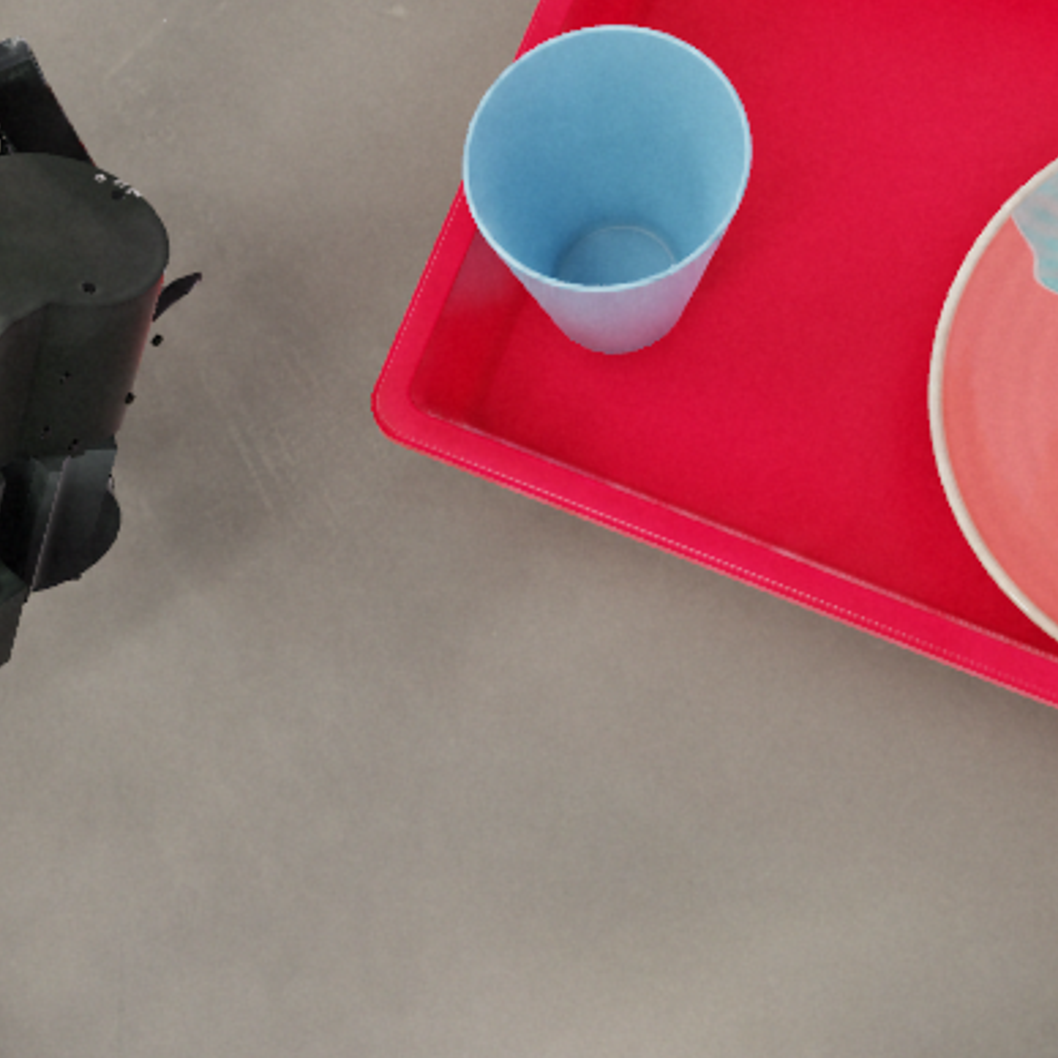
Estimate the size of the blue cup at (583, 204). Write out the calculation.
Actual span ~ 9.2 cm
Endpoints: (536, 299), (668, 35)
Span in pixels = sqrt((668 - 536)**2 + (299 - 35)**2) = 295 px
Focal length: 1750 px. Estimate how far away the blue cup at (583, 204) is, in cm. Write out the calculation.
Depth = focal length * actual span / span in pixels = 1750 * 9.2 / 295 = 54.6 cm
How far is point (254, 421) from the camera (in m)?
0.696
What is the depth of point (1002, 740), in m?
0.638
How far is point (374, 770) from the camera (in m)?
0.670
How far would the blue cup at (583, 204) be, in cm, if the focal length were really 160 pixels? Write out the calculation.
Depth = focal length * actual span / span in pixels = 160 * 9.2 / 295 = 5.0 cm
